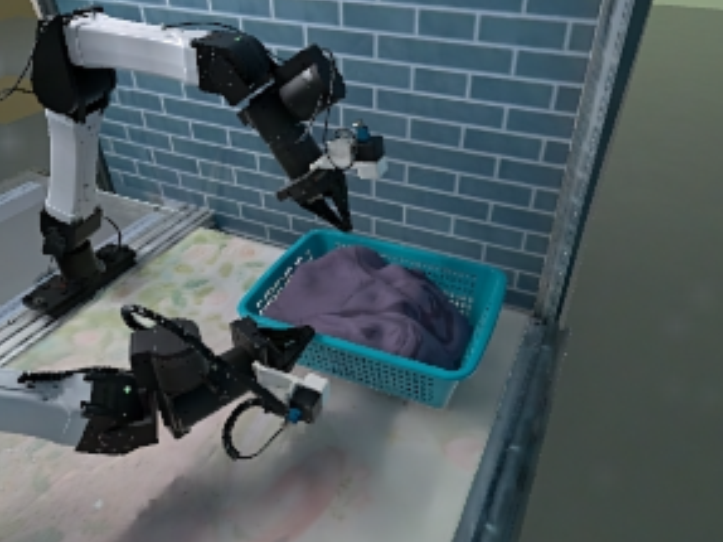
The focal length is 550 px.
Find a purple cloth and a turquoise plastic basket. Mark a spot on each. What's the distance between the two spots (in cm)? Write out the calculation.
Purple cloth: pixel (366, 306), depth ≈ 78.6 cm
Turquoise plastic basket: pixel (492, 278), depth ≈ 85.9 cm
Difference in the image plane ≈ 20.1 cm
Depth difference = 85.9 − 78.6 = 7.3 cm
Straight-line distance = √(difference in the image plane² + depth difference²) = √(20.1² + 7.3²) = 21.4 cm
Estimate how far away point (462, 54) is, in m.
0.80
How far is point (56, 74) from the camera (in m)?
0.70
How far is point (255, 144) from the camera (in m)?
1.05
